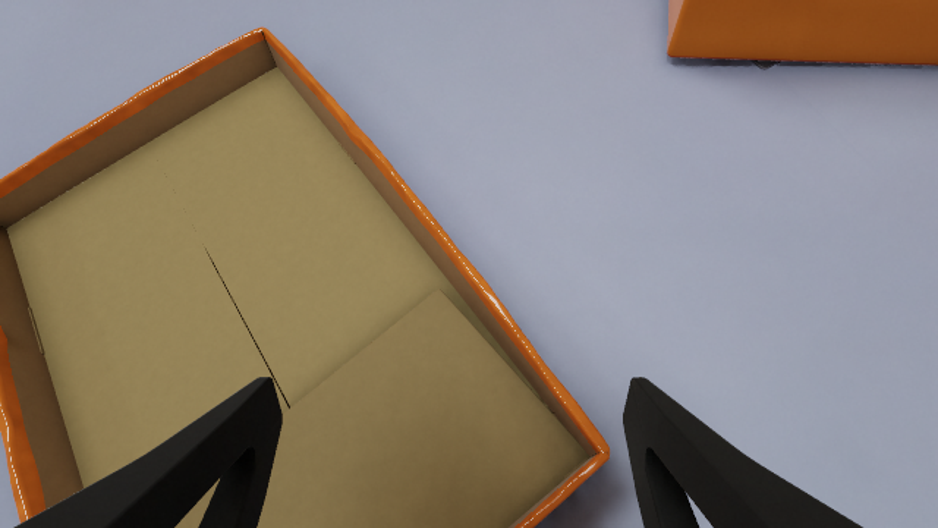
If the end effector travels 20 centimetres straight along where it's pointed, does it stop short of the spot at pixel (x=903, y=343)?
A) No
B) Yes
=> A
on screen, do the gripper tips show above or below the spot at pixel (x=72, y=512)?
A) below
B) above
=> B
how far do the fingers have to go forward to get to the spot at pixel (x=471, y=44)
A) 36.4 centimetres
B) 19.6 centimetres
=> A
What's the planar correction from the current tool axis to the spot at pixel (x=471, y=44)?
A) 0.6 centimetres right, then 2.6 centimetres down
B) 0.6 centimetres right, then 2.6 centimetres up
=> B
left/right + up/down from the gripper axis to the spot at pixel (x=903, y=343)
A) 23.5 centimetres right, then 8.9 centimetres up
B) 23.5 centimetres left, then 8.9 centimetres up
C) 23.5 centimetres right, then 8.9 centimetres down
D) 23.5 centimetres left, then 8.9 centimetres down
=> C
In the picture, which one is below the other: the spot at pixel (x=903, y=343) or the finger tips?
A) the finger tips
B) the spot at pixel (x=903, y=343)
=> A
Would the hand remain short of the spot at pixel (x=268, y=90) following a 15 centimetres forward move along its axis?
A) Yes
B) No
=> A
